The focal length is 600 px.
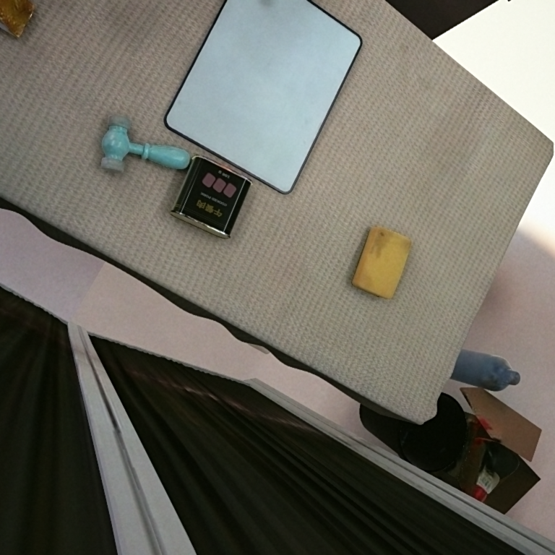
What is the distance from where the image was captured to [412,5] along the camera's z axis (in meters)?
1.25

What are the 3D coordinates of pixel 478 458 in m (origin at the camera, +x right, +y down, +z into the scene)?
(0.550, 0.496, 1.647)

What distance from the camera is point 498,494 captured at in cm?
172.5

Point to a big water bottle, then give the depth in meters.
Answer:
(475,363), 1.635 meters

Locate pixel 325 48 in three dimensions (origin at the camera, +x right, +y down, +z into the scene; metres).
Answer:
(0.078, -0.370, 0.972)

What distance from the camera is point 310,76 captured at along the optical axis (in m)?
0.96

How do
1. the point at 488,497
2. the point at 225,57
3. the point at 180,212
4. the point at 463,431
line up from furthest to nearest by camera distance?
the point at 488,497
the point at 463,431
the point at 225,57
the point at 180,212

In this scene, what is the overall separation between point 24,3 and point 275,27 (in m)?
0.36

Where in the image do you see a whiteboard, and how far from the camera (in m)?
(280,109), 0.948 m

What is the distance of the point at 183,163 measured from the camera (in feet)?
2.87

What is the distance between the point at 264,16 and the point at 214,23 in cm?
8.3

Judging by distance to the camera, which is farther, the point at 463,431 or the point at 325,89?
the point at 463,431

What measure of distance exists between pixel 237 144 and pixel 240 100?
0.07 m

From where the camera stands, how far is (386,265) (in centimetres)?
98.5

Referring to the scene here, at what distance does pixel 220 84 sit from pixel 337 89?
0.20 meters

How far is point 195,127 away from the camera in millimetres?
902

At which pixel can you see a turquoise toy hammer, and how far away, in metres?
[115,147], 0.832 metres

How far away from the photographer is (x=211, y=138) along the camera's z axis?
911 millimetres

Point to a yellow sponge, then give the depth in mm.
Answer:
(384, 251), 983 mm

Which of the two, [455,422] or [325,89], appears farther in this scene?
[455,422]

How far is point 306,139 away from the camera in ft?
3.16
